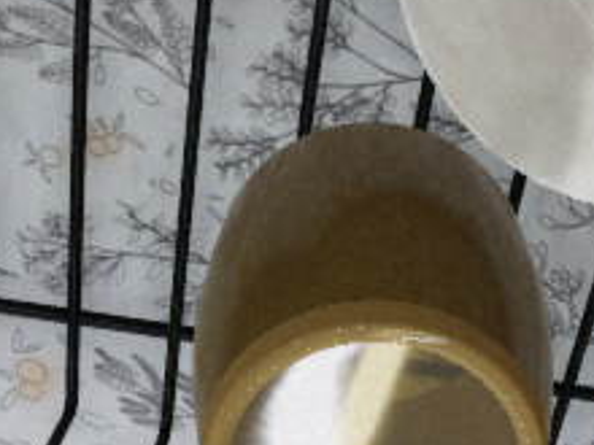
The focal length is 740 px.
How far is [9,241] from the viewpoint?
21.2cm

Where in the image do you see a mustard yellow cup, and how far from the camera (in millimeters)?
(344,314), 97 millimeters

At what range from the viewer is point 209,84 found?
0.641ft

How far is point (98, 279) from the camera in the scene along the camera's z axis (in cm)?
21.3

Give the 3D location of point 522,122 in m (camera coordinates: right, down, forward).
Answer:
(0.040, -0.017, 0.128)

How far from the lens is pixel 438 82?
0.147 metres

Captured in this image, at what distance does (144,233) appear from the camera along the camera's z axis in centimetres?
20.8

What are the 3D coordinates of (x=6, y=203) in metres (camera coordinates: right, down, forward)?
(-0.076, -0.004, 0.209)

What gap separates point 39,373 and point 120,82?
0.291ft

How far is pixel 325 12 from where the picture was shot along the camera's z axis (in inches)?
6.34

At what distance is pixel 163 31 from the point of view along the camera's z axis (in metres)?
0.193

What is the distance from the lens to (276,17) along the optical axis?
18.9cm
